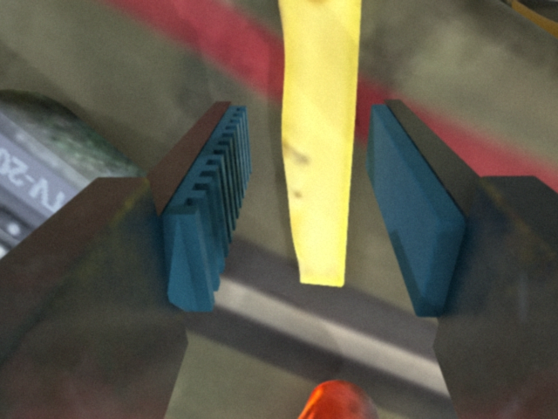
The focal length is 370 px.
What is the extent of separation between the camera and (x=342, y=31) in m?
0.083

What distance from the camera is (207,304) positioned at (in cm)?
5.1

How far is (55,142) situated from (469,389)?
0.093 metres

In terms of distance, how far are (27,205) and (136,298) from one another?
2.77 inches

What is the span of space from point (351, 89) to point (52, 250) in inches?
2.95

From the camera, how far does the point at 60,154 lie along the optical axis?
85 mm

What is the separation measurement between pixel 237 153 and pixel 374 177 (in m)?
0.029

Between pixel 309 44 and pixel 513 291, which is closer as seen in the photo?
pixel 513 291

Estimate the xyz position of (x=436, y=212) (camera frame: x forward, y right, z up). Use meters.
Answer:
(0.042, 0.018, 0.000)

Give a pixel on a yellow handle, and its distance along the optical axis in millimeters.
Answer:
[328, 127], 91 millimeters

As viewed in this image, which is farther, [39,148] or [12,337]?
[39,148]

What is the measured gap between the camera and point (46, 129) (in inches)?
3.42

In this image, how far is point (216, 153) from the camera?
6.1cm

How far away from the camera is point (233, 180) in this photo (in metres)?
0.068

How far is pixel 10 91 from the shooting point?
0.287ft

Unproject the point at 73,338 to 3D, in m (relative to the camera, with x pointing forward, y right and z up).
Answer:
(0.027, -0.015, -0.009)

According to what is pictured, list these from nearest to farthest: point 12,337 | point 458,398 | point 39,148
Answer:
1. point 12,337
2. point 458,398
3. point 39,148

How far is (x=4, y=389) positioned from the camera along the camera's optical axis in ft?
0.068
